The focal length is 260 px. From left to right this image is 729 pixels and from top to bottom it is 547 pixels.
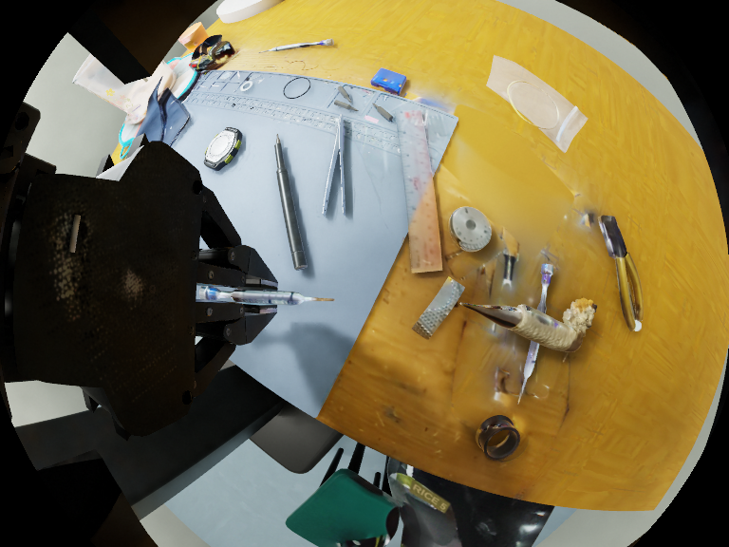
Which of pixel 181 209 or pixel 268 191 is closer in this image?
pixel 181 209

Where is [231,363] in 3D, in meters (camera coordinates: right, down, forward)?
(-0.457, 0.308, 0.790)

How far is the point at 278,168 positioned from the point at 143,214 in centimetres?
16.9

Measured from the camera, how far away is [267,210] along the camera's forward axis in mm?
212

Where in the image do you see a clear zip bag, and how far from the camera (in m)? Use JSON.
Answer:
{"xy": [539, 95], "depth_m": 0.186}

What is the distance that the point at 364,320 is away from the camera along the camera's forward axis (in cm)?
19.1

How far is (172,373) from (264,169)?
0.666ft

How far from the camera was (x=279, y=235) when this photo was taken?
0.208 m

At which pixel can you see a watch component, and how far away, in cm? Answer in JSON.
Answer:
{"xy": [218, 147], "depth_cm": 21.6}

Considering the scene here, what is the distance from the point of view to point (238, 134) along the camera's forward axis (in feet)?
0.717

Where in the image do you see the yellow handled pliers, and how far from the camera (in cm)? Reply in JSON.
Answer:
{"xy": [609, 224], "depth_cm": 15.8}

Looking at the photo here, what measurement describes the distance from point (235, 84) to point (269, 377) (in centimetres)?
33.4

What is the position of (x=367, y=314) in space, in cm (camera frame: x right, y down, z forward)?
(0.2, 3.0, 19.1)

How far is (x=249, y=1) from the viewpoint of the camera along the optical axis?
0.248m

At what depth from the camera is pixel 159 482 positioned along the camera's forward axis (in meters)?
0.204

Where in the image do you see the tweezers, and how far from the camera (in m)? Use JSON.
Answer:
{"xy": [335, 154], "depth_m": 0.202}

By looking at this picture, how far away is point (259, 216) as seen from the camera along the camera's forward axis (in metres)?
0.213

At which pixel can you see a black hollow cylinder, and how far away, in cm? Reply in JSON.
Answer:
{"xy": [499, 450], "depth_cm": 15.8}

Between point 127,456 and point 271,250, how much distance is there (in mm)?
376

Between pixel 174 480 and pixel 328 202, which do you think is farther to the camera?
pixel 174 480

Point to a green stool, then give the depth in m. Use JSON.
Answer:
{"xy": [338, 496], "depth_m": 0.482}

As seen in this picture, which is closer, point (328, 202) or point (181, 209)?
point (181, 209)

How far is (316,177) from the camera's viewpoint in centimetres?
20.9
